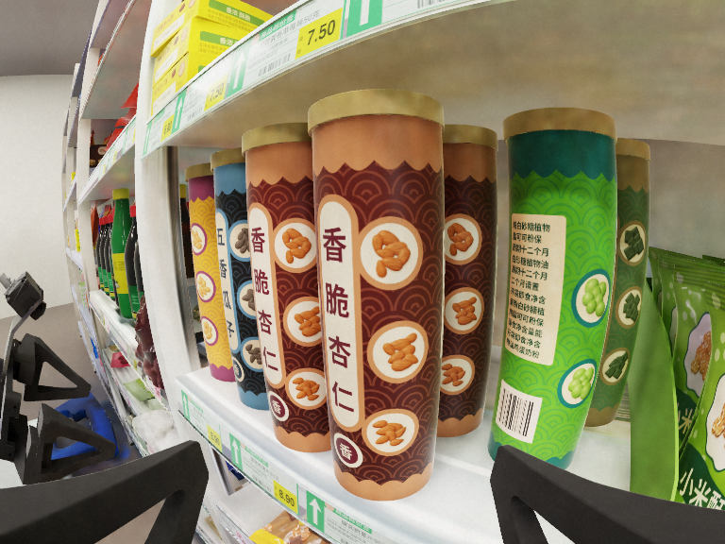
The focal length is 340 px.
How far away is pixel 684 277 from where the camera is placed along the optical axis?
0.480ft

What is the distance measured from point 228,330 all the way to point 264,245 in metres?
0.115

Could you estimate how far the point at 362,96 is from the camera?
132 mm

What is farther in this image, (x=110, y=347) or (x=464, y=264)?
(x=110, y=347)

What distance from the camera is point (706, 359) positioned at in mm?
122

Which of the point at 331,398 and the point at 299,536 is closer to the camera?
the point at 331,398

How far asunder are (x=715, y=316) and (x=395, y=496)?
0.200 m

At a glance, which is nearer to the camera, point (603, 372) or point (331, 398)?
point (331, 398)

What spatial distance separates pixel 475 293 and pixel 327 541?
31.2 cm

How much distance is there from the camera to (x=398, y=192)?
14.1 cm

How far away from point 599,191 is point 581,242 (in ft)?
0.094

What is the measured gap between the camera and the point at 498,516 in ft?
0.226

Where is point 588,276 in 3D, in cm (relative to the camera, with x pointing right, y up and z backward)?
(11.6, -0.2, -14.7)

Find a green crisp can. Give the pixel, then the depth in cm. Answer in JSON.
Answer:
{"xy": [549, 301], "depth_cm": 15.8}

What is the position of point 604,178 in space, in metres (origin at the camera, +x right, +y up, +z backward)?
(0.124, 0.048, -0.138)

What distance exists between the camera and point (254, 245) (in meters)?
0.203

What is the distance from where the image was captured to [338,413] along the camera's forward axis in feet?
0.565

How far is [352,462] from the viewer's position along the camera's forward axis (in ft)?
0.565

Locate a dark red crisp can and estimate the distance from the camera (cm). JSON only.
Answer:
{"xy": [375, 428], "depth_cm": 16.2}
